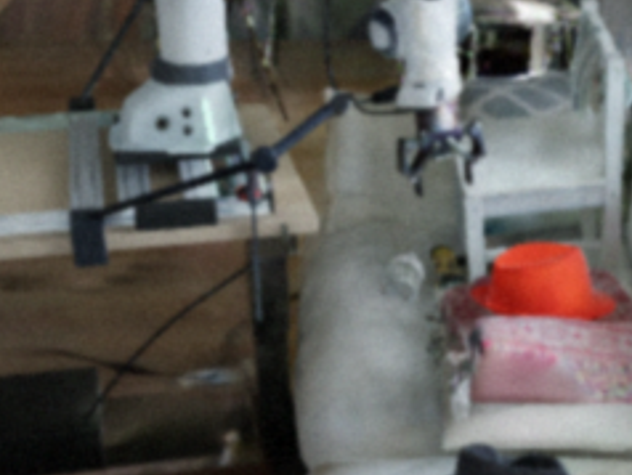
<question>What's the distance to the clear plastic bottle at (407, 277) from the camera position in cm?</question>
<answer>248</answer>
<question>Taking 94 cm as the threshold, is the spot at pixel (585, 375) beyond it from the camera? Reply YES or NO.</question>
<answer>YES</answer>
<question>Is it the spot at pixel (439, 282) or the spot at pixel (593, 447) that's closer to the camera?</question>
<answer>spot at pixel (593, 447)</answer>
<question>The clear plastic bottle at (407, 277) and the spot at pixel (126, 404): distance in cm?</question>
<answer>65</answer>
